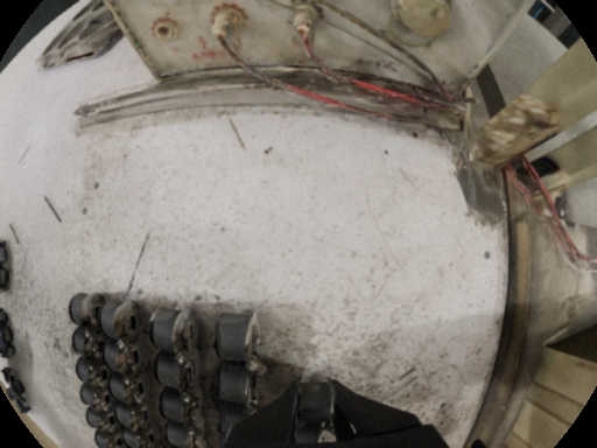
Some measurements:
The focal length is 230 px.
Between the surface at [395, 37] and the metal rail at [130, 102], the one closer to the camera is the surface at [395, 37].
Between the surface at [301, 2] and the surface at [281, 420], the one closer to the camera is the surface at [281, 420].
Between the surface at [161, 13] and the surface at [377, 75], the one closer to the camera is the surface at [161, 13].
